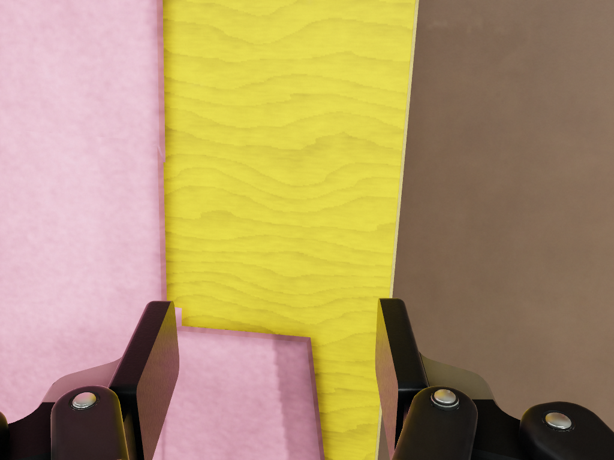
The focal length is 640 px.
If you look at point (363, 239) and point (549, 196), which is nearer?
point (363, 239)

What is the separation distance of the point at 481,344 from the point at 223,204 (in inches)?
6.79

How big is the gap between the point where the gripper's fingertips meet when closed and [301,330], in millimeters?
70

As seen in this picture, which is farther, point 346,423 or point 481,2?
point 481,2

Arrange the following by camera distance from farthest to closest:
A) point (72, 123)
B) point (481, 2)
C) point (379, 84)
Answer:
point (481, 2) → point (72, 123) → point (379, 84)

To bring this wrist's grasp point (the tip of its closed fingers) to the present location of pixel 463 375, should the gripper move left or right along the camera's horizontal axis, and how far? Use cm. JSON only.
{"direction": "right", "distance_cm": 4.0}

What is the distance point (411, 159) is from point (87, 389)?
0.225m

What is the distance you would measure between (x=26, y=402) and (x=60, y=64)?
0.139 m

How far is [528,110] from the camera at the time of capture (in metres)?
0.296

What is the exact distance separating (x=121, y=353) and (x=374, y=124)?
0.131 metres

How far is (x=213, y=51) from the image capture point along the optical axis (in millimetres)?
213

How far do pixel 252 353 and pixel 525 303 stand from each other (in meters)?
0.155

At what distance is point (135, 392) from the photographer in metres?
0.123

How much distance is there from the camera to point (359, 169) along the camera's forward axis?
21.3 centimetres

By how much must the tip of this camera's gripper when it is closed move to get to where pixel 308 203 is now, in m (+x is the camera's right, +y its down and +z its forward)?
(0.008, -0.034, 0.056)

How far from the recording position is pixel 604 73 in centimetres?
28.5

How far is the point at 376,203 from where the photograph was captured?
0.706 ft

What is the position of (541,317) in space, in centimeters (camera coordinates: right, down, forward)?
(11.8, 4.4, 32.0)

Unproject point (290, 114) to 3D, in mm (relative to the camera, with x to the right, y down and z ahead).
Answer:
(-6, -39, 213)

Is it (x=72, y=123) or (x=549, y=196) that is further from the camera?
(x=549, y=196)

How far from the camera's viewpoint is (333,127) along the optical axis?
8.33 inches

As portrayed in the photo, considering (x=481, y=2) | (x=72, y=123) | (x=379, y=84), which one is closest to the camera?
(x=379, y=84)

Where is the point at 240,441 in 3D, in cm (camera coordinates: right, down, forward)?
(-2.6, 8.2, 24.6)

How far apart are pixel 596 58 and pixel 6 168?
0.823 ft

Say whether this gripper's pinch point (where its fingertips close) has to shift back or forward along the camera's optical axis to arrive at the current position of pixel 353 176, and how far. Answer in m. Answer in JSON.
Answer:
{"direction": "forward", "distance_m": 0.050}

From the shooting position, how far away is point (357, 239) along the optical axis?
0.220 meters

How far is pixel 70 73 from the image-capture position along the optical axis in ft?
0.726
